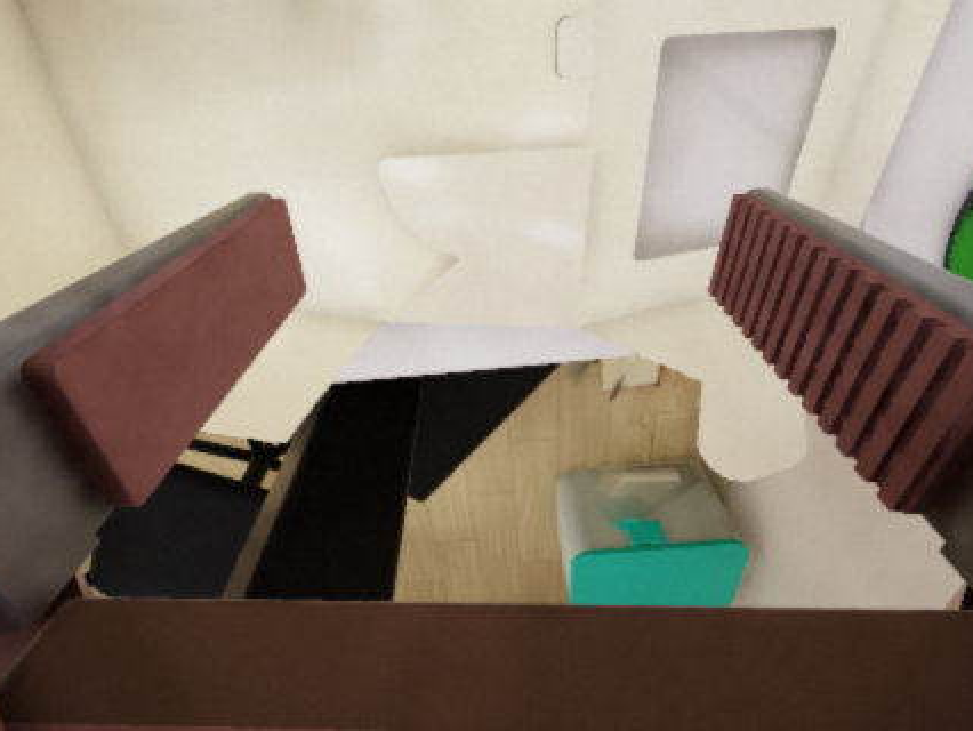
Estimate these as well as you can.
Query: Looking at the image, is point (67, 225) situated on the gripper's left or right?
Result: Going by the photo, left.
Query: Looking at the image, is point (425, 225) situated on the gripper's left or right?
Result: Going by the photo, left.
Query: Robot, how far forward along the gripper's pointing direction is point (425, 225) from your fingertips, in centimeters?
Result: Still 6.8cm.
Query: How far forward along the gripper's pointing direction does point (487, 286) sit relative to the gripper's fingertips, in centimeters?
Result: 7.1cm from the fingertips.
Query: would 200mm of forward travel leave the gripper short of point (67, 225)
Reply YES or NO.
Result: NO
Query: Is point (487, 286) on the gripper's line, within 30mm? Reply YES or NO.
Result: NO
